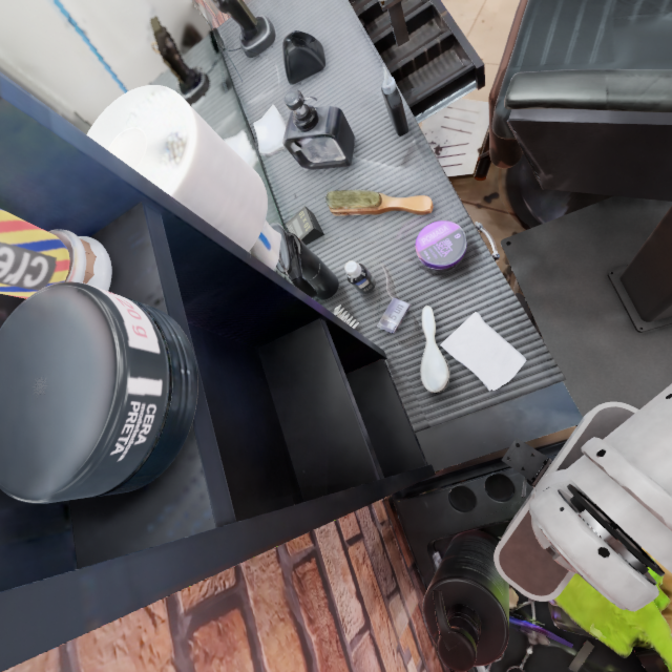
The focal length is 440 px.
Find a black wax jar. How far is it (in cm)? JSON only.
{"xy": [54, 359], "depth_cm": 17.9}
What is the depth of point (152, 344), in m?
0.179
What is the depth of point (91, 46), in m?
0.450
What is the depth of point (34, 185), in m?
0.214
